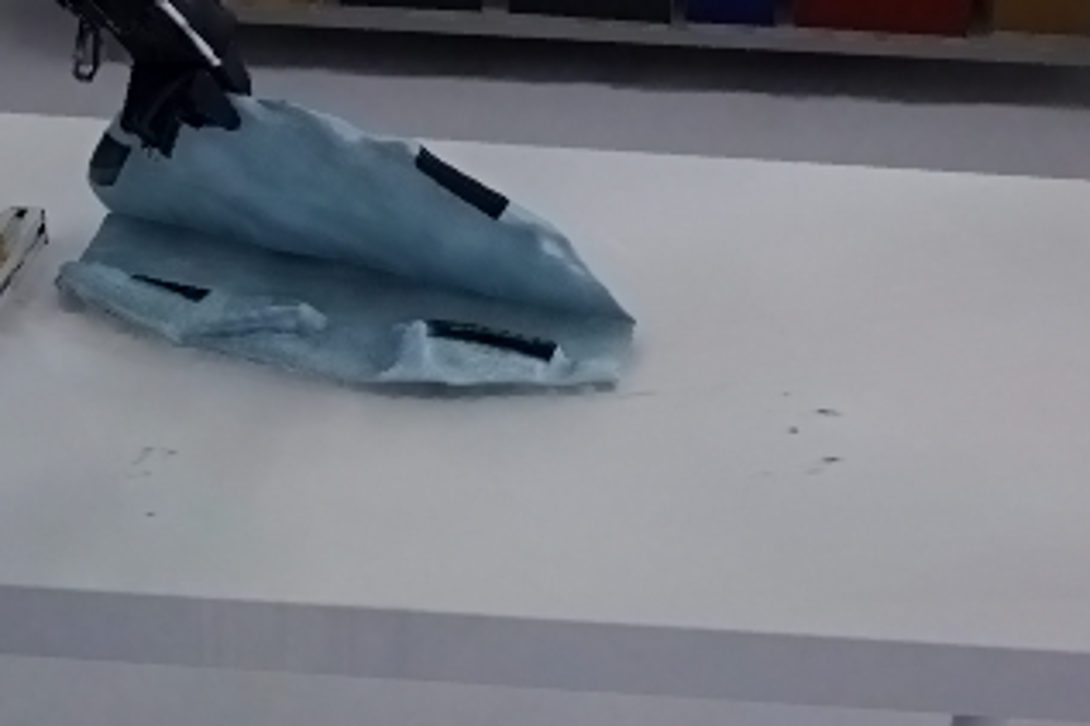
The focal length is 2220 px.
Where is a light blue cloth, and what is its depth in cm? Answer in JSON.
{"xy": [352, 246], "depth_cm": 114.2}
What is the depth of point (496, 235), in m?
1.077
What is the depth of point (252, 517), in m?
0.942
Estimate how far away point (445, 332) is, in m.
1.056
